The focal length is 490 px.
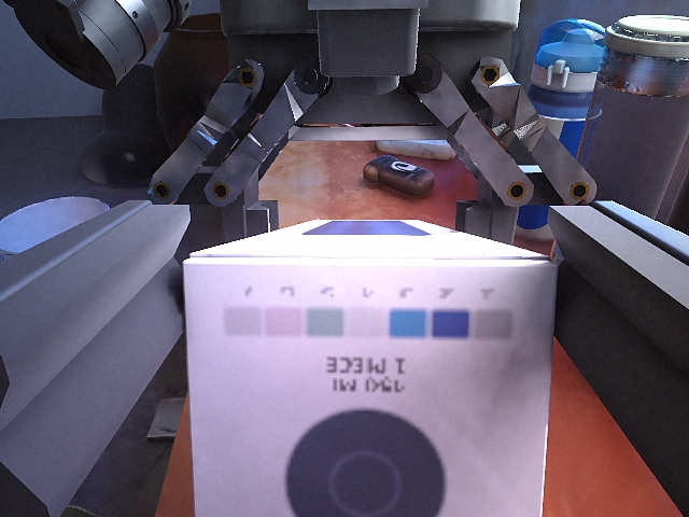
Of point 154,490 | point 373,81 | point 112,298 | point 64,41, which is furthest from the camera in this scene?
point 154,490

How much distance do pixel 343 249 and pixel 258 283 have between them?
2.2 cm

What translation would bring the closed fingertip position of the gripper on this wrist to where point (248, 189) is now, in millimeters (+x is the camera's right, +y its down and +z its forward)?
(-38, -21, 66)

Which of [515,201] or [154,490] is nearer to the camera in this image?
[515,201]

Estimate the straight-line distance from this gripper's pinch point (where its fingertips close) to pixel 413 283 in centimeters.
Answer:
2.2

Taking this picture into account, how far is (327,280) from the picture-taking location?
89 mm

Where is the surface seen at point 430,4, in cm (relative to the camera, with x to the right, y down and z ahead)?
(2.5, -7.3, 14.2)

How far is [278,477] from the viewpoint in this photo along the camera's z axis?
0.095 m

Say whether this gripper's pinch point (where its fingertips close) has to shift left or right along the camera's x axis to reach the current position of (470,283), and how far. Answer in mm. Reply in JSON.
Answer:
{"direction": "right", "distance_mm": 18}

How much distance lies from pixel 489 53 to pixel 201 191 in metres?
0.103

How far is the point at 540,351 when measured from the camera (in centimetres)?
8.9

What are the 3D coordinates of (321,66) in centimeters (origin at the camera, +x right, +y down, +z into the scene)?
(-0.6, -4.8, 12.3)

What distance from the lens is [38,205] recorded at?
4.630ft

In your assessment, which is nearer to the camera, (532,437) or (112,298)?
(112,298)

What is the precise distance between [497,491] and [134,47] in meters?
0.316

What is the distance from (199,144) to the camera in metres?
0.159

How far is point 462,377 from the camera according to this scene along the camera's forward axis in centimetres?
9.1

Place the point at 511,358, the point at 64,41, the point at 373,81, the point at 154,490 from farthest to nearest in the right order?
the point at 154,490 → the point at 64,41 → the point at 373,81 → the point at 511,358

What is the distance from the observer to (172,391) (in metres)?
1.216

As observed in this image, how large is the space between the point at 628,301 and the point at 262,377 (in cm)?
6.2

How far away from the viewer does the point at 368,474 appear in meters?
0.095

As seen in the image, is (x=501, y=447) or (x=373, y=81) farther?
(x=373, y=81)

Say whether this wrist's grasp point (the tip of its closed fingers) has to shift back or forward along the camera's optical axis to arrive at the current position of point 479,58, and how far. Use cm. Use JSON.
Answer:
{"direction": "forward", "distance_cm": 4.6}

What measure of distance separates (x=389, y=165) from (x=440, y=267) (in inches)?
21.89

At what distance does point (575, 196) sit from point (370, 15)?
0.293 feet

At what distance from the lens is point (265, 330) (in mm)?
91

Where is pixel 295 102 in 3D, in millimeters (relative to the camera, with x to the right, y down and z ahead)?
(-15, -49, 156)
